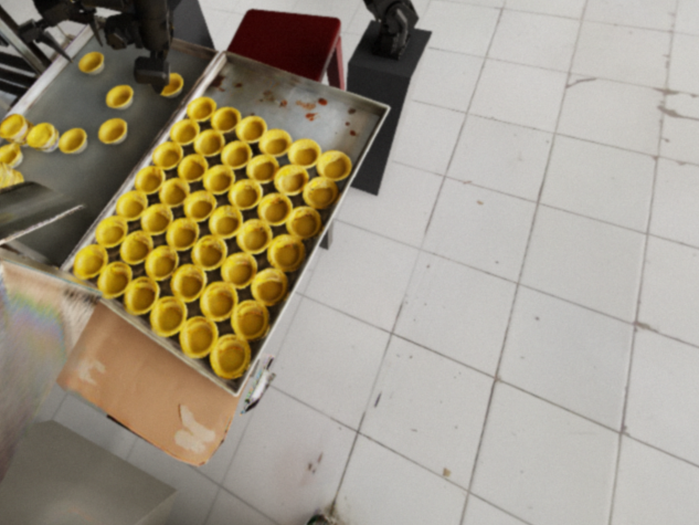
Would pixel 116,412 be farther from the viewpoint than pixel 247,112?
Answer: no
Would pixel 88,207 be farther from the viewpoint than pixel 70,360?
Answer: yes
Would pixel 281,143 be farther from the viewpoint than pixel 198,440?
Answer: yes
